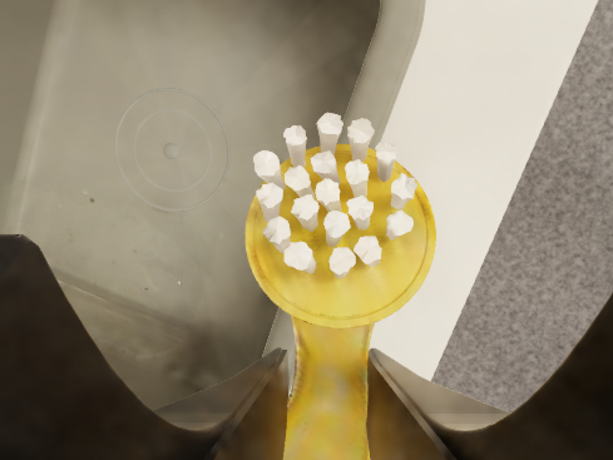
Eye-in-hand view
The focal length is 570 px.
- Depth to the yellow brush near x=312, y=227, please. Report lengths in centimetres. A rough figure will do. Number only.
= 12
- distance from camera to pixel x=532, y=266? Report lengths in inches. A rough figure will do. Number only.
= 32
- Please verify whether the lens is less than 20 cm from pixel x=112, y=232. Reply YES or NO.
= NO
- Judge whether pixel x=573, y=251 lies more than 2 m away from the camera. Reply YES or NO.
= NO
